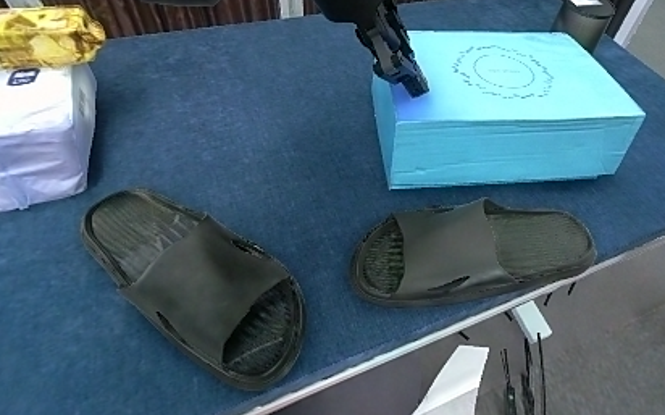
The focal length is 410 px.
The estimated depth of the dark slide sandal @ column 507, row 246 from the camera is 0.432 metres.
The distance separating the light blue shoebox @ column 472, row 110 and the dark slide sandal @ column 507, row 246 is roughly 0.155 metres.
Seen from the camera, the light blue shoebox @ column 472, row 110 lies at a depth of 0.402 metres.
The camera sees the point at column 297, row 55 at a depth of 0.659 metres.
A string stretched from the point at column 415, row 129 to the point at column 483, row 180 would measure 0.116 metres.
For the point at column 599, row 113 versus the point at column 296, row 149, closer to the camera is the point at column 599, row 113.
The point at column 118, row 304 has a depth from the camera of 0.442 metres.
